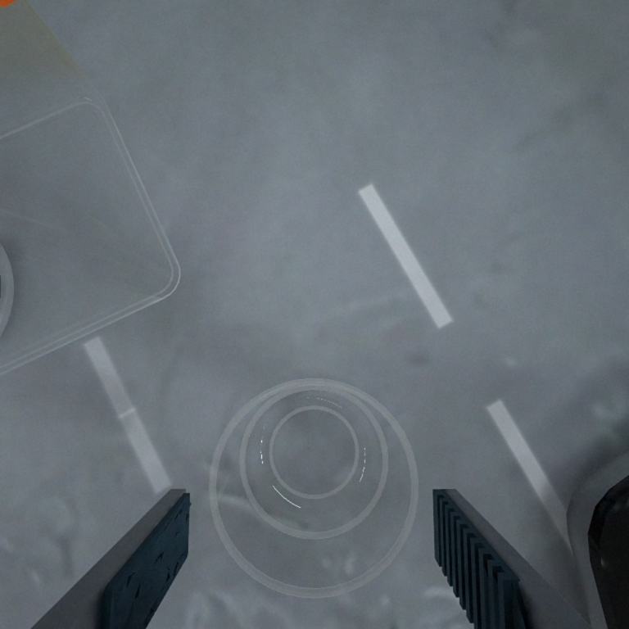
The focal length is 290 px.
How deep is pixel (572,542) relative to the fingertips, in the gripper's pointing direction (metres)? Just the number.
0.036

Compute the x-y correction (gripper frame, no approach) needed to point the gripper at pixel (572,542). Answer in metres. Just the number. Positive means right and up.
[0.125, -0.031]

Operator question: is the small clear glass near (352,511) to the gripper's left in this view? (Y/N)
N

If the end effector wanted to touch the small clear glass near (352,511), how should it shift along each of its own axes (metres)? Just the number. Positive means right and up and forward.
[0.019, -0.017, 0.037]

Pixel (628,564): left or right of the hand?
right

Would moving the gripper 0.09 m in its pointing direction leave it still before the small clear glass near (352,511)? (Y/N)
N

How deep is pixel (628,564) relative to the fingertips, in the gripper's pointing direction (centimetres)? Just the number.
1.4

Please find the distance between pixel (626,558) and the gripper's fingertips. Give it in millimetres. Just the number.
130

